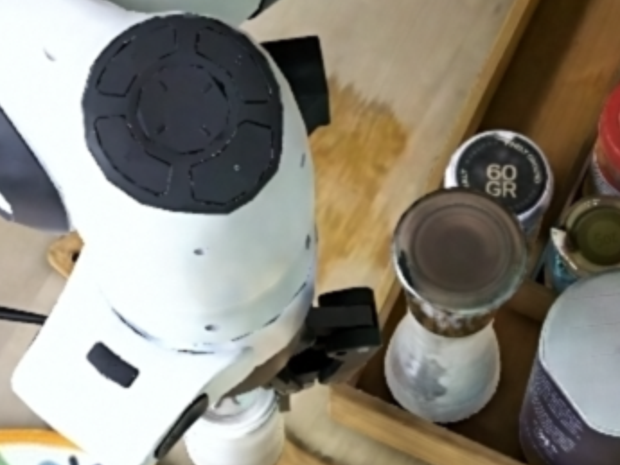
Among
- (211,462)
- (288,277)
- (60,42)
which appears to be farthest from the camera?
(211,462)

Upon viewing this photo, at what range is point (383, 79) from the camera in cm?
147.1

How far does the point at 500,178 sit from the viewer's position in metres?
1.349

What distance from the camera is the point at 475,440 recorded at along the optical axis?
1.388 meters

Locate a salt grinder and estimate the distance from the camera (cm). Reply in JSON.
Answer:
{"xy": [448, 370], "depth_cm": 133.2}

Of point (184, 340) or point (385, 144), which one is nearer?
point (184, 340)

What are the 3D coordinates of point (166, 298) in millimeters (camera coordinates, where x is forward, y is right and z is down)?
(933, -51, 24)

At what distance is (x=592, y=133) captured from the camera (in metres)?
1.408

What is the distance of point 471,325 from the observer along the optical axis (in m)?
1.255

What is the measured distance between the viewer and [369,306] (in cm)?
112.2

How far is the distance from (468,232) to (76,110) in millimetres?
384

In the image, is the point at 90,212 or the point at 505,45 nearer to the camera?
the point at 90,212

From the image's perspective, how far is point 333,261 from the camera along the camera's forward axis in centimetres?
143.4

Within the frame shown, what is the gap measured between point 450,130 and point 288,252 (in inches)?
21.17

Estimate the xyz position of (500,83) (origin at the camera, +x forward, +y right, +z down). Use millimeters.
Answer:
(1459, 106, -83)

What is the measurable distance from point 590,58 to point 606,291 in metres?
0.231

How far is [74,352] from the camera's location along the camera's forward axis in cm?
100.1

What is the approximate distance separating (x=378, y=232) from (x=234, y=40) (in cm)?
56.2
